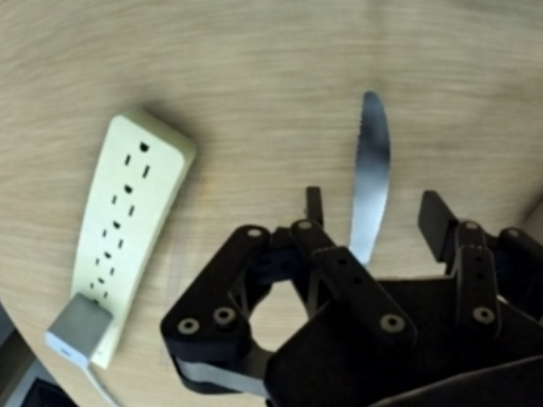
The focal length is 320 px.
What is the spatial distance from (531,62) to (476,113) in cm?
5.1

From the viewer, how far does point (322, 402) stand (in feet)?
0.191

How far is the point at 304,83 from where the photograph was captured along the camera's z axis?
16.0 centimetres

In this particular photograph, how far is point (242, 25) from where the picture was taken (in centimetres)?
15.0

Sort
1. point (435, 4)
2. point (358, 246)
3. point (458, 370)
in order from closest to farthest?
point (458, 370)
point (435, 4)
point (358, 246)

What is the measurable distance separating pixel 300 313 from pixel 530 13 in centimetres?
25.5

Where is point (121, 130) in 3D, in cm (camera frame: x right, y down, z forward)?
(-8.2, -3.8, 16.1)

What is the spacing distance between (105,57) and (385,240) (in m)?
0.209

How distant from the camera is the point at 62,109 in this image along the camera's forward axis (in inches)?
7.19

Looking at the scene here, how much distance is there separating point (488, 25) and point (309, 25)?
10.1cm

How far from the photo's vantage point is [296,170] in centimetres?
18.2

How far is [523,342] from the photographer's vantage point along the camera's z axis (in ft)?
0.204

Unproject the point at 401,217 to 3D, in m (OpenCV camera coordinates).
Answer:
(0.080, 0.009, 0.188)

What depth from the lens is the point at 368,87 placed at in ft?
0.513

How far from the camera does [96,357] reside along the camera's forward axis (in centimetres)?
27.2

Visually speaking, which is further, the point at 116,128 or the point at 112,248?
the point at 112,248

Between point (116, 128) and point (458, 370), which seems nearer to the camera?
point (458, 370)
